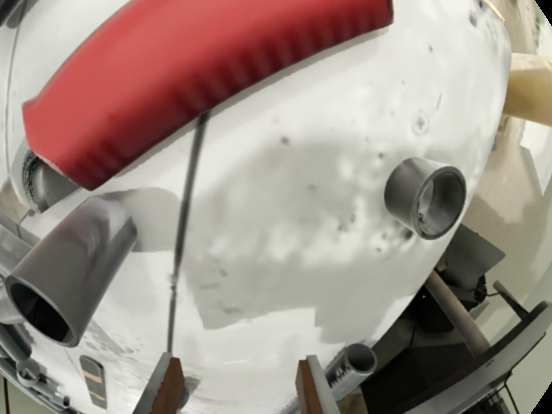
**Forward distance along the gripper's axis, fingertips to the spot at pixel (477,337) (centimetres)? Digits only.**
4

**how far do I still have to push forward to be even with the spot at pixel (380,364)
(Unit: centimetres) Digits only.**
19

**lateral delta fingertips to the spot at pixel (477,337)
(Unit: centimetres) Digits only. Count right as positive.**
21

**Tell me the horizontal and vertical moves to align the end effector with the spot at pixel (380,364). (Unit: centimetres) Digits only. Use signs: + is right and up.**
22, -24

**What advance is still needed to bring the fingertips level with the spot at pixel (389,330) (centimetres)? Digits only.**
22

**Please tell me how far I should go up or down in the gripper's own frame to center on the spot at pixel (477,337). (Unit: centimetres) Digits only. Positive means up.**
-7

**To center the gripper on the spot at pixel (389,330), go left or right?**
right

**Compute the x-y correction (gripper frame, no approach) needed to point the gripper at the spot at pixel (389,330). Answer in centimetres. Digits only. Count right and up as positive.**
24, -19

